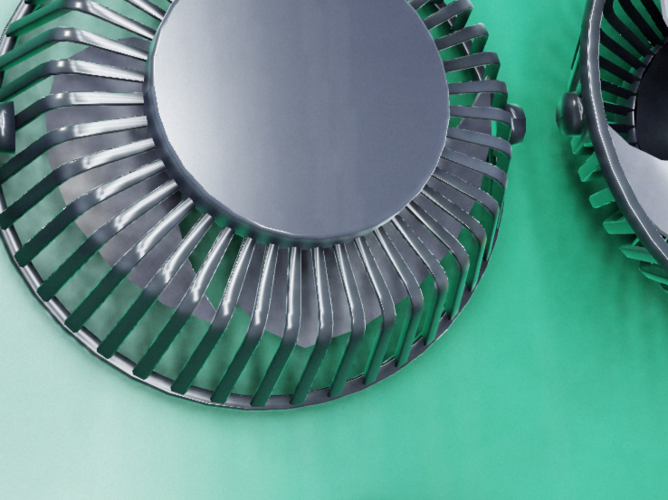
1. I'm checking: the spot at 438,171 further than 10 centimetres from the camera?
Yes
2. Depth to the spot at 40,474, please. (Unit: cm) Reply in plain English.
From the viewpoint of this photo, the spot at 40,474 is 28.7 centimetres away.
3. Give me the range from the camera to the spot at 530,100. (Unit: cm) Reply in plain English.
The spot at 530,100 lies at roughly 34.7 centimetres from the camera.
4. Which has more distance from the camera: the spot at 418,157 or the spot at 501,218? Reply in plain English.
Of the spot at 501,218 and the spot at 418,157, the one sitting further away is the spot at 501,218.
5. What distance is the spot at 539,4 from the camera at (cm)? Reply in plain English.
The spot at 539,4 has a depth from the camera of 35.4 centimetres.
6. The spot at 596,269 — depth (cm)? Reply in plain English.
The spot at 596,269 has a depth from the camera of 34.2 centimetres.
